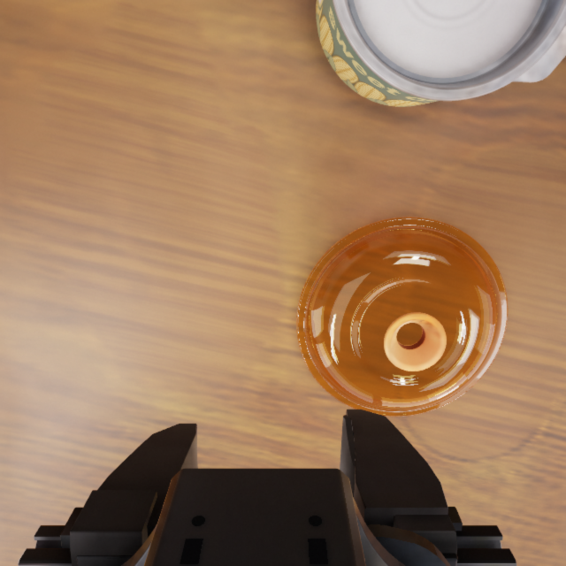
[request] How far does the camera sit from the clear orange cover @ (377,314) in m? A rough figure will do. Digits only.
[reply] 0.20
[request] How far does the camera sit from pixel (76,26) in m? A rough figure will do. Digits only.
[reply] 0.19
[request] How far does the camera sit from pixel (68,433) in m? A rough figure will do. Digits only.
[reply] 0.23
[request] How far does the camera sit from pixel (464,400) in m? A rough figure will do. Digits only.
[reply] 0.23
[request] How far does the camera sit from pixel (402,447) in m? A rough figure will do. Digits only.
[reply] 0.13
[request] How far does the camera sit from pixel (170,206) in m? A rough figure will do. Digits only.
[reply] 0.21
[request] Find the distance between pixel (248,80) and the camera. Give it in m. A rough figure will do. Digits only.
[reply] 0.19
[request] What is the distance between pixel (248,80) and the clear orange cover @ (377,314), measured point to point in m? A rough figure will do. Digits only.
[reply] 0.10
